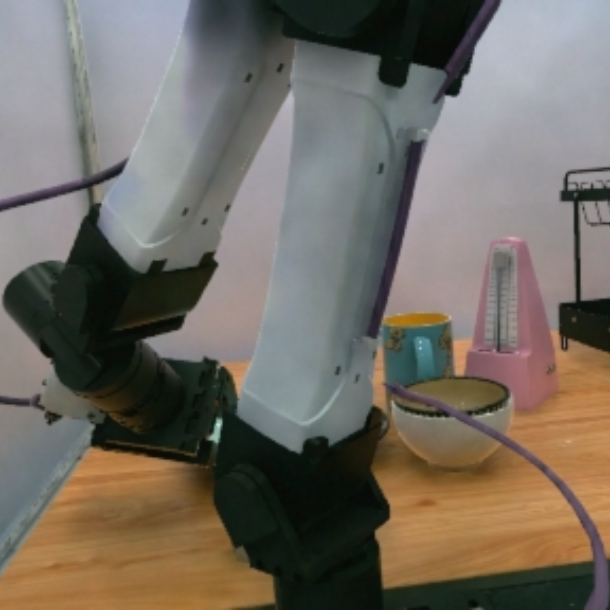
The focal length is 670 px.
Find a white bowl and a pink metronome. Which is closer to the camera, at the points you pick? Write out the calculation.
White bowl: pixel (458, 454), depth ≈ 60.9 cm
Pink metronome: pixel (513, 303), depth ≈ 80.8 cm
Compare the depths: 60.9 < 80.8
Answer: white bowl
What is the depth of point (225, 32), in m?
0.323
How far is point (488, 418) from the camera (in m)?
0.601
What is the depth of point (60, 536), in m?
0.569
